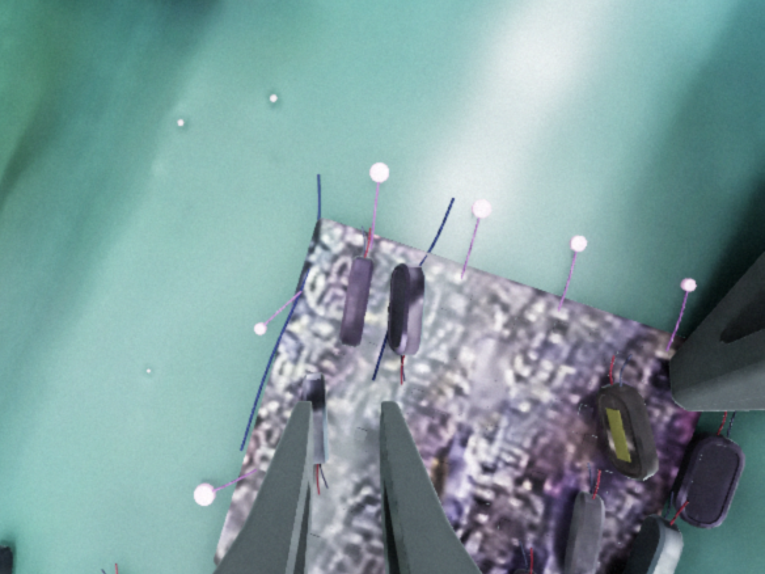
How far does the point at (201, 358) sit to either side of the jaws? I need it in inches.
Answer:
Just about 1.5 inches to the left.
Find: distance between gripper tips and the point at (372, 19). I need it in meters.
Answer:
roughly 0.094 meters
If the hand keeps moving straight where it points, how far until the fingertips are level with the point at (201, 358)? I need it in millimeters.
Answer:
24 millimeters or so.
